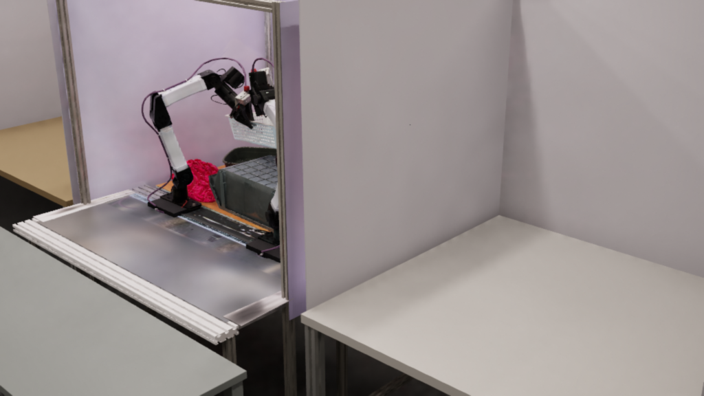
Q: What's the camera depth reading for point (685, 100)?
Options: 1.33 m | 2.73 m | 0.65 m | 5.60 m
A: 2.73 m
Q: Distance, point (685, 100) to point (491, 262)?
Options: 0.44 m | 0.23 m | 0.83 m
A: 0.83 m
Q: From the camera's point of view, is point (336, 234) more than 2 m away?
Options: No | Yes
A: Yes
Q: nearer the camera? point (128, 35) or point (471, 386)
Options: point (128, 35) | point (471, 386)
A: point (471, 386)
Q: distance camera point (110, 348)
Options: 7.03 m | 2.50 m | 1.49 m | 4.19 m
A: 2.50 m
